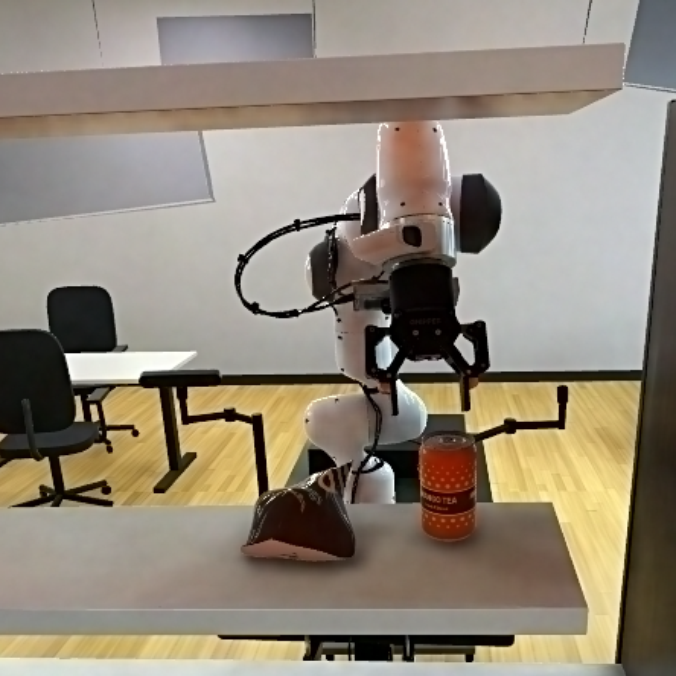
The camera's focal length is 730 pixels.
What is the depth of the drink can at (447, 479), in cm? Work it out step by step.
Physical size ~ 11.5 cm
Edge pixels: (447, 429), (447, 541)
Apparent size = 541 - 429 = 112 px
Depth = focal length * physical size / apparent size = 730 * 11.5 / 112 = 75.0 cm
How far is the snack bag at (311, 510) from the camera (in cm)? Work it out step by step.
Physical size ~ 9.6 cm
Edge pixels: (253, 510), (345, 510)
Apparent size = 345 - 253 = 92 px
Depth = focal length * physical size / apparent size = 730 * 9.6 / 92 = 76.2 cm
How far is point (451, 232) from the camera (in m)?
0.832
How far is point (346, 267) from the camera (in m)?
1.273
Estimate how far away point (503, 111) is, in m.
0.638
